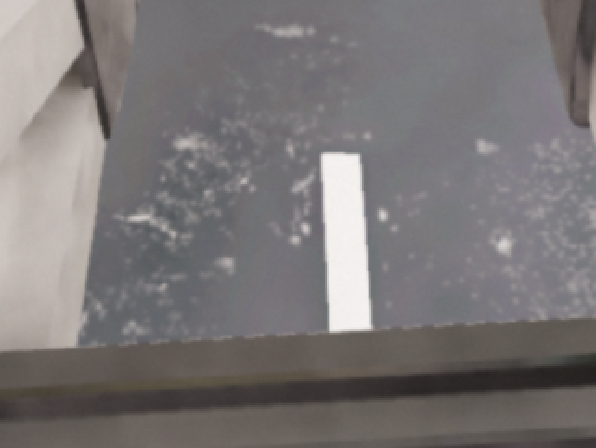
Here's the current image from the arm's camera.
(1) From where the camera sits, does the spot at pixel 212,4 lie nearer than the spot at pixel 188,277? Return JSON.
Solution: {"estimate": false}
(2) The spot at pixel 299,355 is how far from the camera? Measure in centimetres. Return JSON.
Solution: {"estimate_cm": 9.3}
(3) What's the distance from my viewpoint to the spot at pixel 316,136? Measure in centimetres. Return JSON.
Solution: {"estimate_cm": 32.7}
